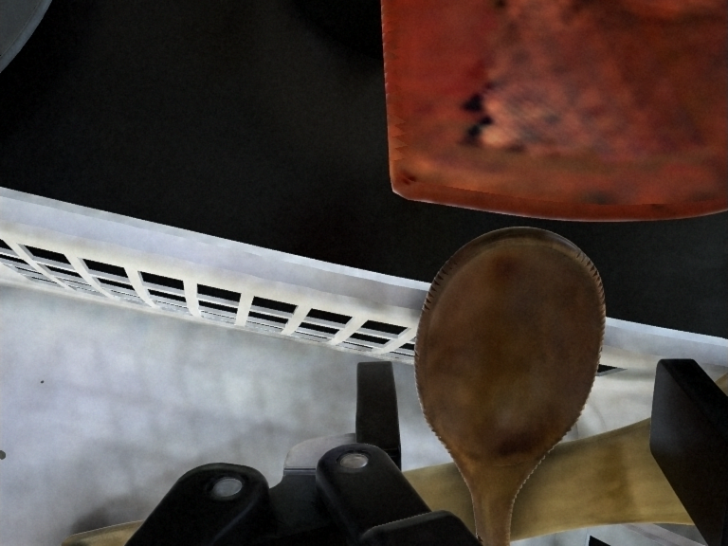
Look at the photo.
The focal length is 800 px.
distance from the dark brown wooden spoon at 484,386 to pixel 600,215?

About 111 mm.

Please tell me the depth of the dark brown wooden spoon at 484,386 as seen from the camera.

About 185 mm.

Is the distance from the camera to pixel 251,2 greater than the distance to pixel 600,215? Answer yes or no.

Yes.

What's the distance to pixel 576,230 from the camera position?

About 309 mm.

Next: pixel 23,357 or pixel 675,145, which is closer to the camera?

Pixel 675,145.

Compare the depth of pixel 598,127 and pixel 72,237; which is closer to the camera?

Pixel 598,127.

